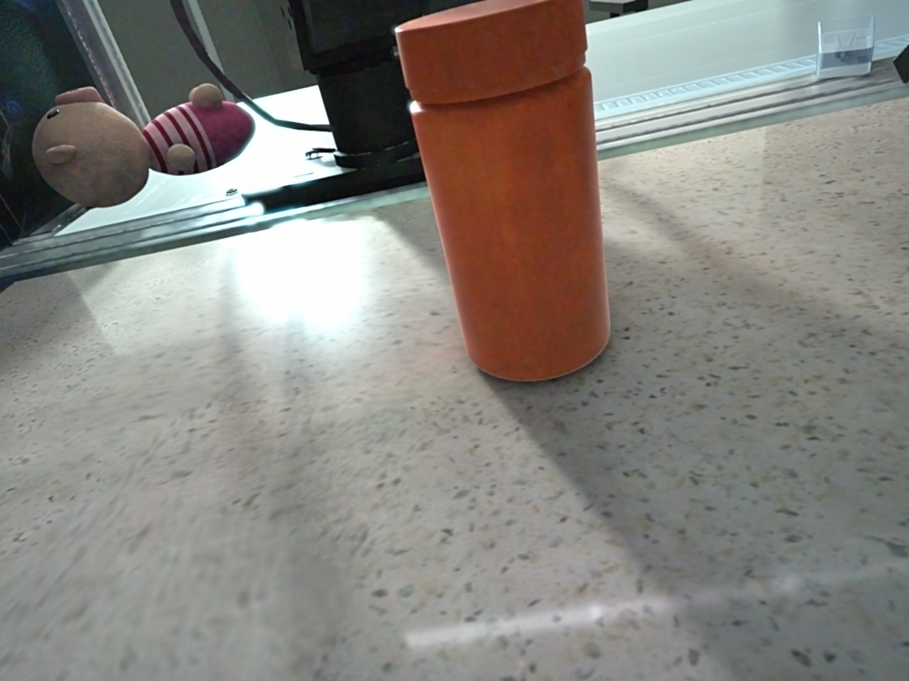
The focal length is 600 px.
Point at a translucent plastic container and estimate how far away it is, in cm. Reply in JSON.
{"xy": [833, 47], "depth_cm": 41.3}
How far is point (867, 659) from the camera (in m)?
0.110
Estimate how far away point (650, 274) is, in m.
0.243
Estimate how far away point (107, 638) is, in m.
0.148
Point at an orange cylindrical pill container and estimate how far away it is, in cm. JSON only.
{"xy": [507, 197], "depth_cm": 16.3}
